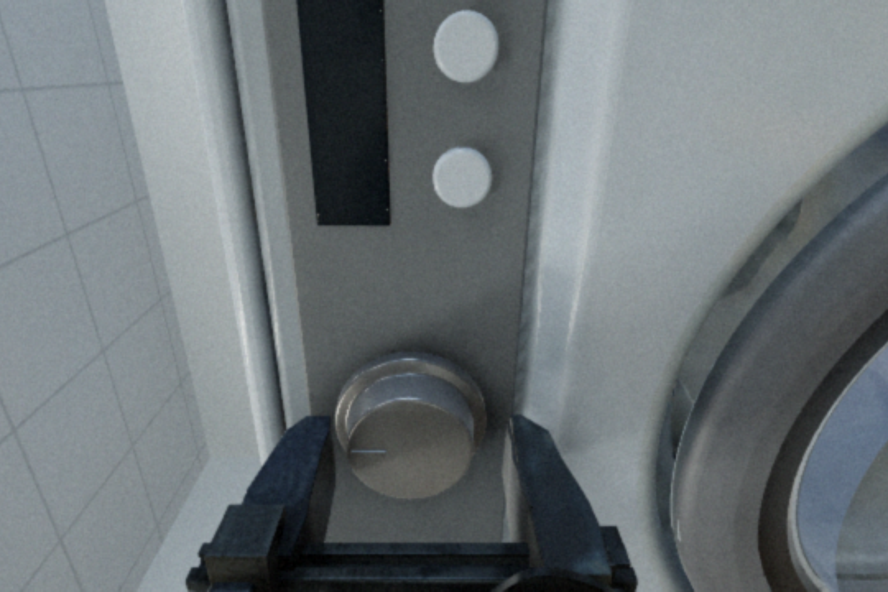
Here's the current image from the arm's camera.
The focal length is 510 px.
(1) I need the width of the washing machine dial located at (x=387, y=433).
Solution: roughly 4.9 cm
